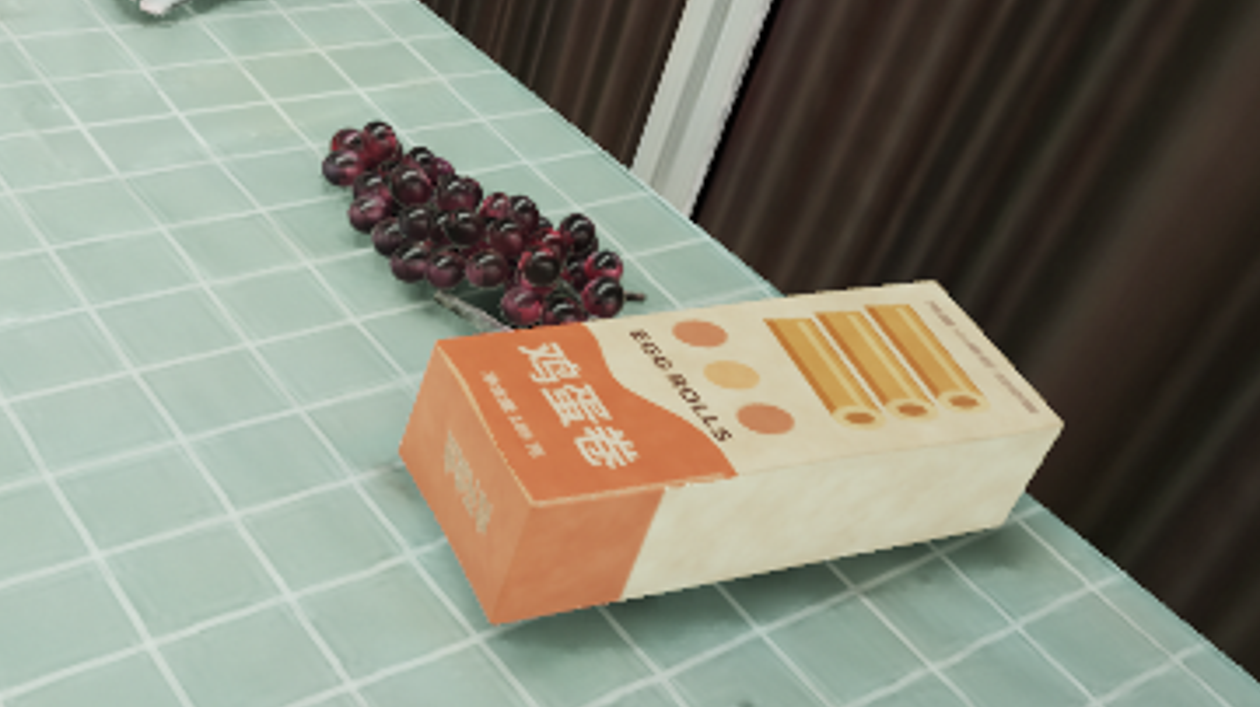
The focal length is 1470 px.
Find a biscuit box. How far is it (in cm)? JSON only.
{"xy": [638, 474], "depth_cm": 45.5}
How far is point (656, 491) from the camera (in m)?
0.452
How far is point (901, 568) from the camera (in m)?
0.535
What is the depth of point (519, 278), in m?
0.577
